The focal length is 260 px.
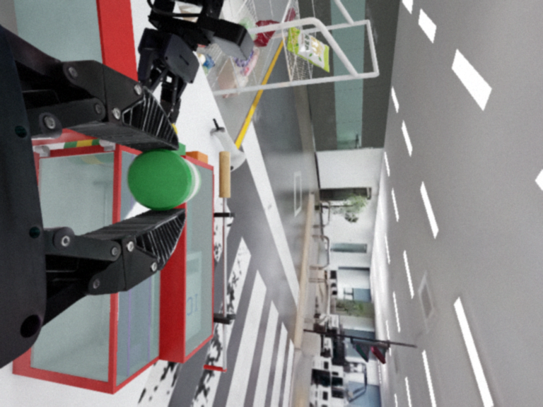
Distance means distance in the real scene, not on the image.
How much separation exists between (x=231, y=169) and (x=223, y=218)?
49.6 centimetres

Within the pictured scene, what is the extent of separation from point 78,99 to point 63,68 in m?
0.015

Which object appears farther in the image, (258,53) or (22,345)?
(258,53)

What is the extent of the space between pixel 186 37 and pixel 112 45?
202 mm

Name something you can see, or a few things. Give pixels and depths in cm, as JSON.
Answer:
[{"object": "white wire rack", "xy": [286, 25], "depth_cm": 110.6}, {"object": "long rod", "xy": [227, 180], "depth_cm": 45.6}, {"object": "scanner", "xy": [220, 131], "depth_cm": 84.7}]

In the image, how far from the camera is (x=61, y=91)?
10.5 centimetres

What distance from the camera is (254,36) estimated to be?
1435mm

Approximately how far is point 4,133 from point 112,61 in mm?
250

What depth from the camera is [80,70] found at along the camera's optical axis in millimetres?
99

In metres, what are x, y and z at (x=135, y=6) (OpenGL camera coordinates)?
(-0.287, 0.415, -0.558)

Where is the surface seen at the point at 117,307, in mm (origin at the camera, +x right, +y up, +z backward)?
(-177, -119, -303)

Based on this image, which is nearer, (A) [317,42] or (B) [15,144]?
(B) [15,144]

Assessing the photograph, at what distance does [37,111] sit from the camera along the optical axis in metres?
0.082

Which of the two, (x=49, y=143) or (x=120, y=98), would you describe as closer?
(x=120, y=98)

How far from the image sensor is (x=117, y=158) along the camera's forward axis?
0.311 m

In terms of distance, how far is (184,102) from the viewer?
72.6 centimetres

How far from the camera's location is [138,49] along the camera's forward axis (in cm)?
40.9

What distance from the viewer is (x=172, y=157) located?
0.169 meters
